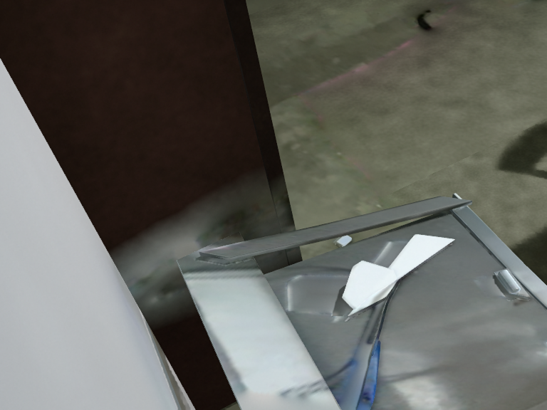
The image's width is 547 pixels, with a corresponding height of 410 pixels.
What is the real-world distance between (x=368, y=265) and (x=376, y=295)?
0.252 ft

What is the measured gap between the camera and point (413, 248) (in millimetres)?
1564

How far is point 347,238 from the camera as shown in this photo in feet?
8.804

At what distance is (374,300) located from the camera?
148.1 centimetres

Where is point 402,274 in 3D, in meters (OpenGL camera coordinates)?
(0.313, -0.169, -1.522)

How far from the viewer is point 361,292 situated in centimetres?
148.9

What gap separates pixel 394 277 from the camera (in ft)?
4.968

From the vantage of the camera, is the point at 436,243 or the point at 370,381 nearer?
the point at 370,381

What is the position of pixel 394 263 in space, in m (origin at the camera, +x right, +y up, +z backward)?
(0.297, -0.143, -1.540)

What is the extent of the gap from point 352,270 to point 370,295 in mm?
72

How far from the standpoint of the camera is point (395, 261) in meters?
1.542

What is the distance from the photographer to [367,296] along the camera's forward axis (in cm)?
148.8

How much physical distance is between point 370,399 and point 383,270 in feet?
1.104

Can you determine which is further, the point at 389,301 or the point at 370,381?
the point at 389,301

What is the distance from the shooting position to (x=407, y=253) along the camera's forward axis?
1.554 metres

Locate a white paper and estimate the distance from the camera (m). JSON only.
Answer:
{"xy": [366, 292], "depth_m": 1.490}

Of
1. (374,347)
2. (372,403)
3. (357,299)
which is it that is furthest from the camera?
(357,299)

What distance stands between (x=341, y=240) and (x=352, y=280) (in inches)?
46.98
